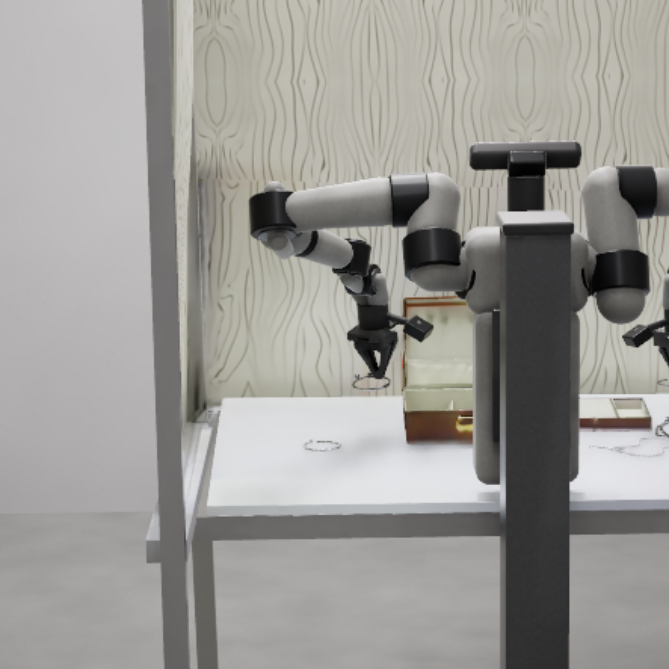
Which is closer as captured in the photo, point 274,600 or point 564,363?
point 564,363

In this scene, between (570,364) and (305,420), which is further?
(305,420)

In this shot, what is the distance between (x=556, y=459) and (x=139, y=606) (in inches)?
86.84

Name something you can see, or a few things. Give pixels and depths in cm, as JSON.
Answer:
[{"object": "brown jewelry tray", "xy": [627, 420], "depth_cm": 419.1}]

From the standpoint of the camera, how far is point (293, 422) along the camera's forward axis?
14.136 ft

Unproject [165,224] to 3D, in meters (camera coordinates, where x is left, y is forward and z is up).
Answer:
(0.267, 3.626, 0.174)

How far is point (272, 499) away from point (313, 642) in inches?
62.13

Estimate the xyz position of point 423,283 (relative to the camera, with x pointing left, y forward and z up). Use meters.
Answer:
(-0.143, 3.681, 0.082)

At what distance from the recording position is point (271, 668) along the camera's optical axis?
5143mm

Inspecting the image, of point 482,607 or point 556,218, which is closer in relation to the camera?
point 556,218

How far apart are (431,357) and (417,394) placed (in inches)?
3.16

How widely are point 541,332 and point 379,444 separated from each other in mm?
659

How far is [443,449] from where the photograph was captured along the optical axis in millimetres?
4093

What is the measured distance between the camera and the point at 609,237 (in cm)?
368.1

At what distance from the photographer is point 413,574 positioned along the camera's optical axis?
5.797m

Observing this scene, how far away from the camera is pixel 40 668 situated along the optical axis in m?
5.168

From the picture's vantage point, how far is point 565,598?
11.941 ft

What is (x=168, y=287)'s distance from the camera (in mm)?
3646
